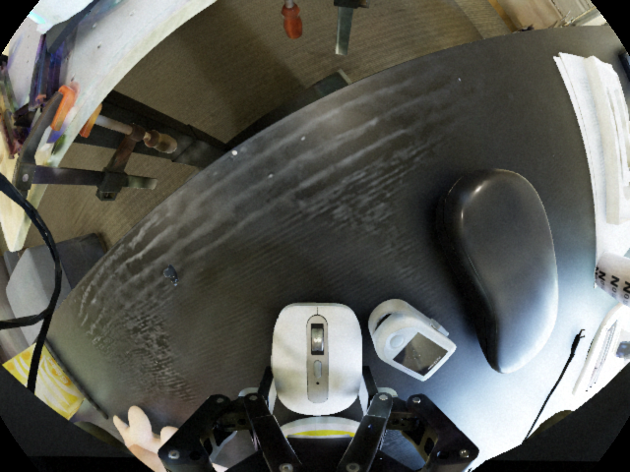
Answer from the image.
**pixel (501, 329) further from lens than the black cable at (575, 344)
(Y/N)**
N

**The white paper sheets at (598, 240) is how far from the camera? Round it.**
16 cm

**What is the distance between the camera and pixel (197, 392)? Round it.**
18 cm

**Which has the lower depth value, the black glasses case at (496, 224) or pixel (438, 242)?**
the black glasses case at (496, 224)

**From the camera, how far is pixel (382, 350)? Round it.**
14 cm

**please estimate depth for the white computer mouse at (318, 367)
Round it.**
14 cm

